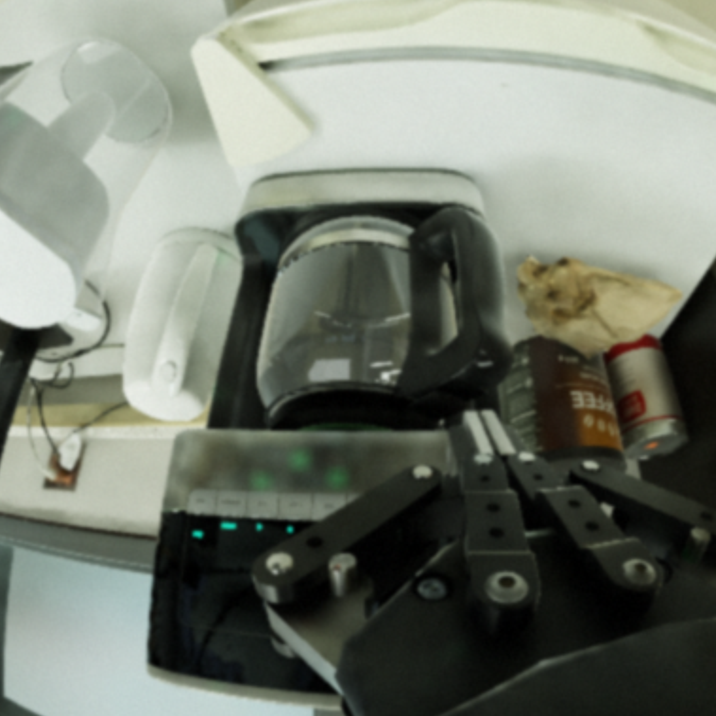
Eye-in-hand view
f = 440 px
Q1. Work out how much the end effector should move sideways and vertically to point at the crumpled bag seen at (x=622, y=312).
A1. 18.8 cm to the right / 1.7 cm up

Q2. Lateral offset, tool tip to the water filter pitcher seen at (x=44, y=131)?
A2. 28.8 cm to the left

Q3. What 3D move, in the hand's own frame, puts the fingertips on the off-white panel seen at (x=278, y=33)?
A3. 11.5 cm to the left / 23.4 cm up / 15.1 cm forward

Q4. Fingertips to the glass coffee pot seen at (x=340, y=276): how far?
A4. 15.4 cm

